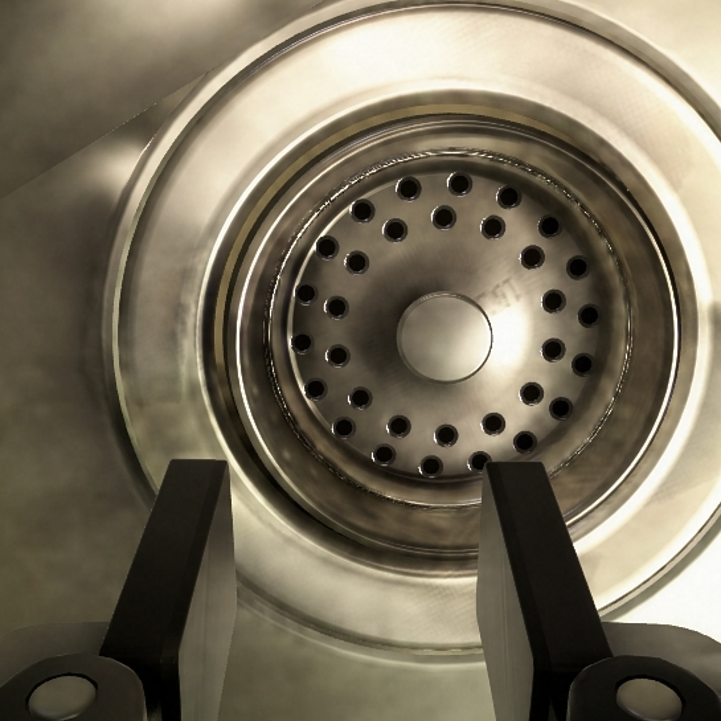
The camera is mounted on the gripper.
* **the sink strainer @ (x=347, y=306) camera depth:** 203 millimeters
* **farther one between the point at (x=524, y=619) and the point at (x=322, y=138):** the point at (x=322, y=138)
* **point-to-point distance the point at (x=183, y=89)–the point at (x=377, y=192):** 47 millimeters
* **estimated depth of the point at (x=183, y=89):** 168 millimeters
